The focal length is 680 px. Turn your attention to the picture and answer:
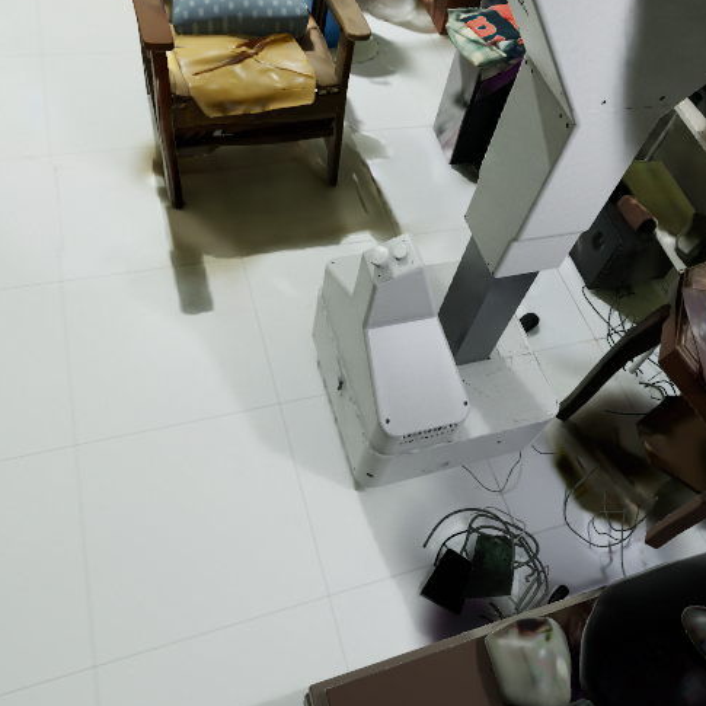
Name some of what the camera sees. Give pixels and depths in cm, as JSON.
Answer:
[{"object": "yellow creased sheet", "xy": [210, 60], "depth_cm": 185.1}, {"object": "wooden chair", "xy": [162, 72], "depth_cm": 170.9}]

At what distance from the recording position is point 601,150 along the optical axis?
1.025m

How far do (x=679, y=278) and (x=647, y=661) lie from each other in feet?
2.552

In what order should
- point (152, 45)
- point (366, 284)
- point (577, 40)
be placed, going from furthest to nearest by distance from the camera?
point (152, 45), point (366, 284), point (577, 40)

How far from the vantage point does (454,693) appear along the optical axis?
129.1 centimetres

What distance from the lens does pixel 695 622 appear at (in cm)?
118.8

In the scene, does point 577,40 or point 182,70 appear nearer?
point 577,40

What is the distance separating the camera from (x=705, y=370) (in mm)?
1289

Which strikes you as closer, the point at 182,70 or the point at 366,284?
the point at 366,284

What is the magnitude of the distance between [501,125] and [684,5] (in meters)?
0.380

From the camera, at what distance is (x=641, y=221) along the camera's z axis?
196.5cm

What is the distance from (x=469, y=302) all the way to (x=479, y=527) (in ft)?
1.951

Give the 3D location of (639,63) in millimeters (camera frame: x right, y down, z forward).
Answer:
(392, -396, 882)

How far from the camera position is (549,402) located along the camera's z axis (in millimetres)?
1634

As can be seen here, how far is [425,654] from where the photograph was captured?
1343 millimetres

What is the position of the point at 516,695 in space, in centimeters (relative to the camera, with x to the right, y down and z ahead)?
(29.9, 61.9, 125.2)

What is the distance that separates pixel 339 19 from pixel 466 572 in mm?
1454

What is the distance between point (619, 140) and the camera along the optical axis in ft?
3.331
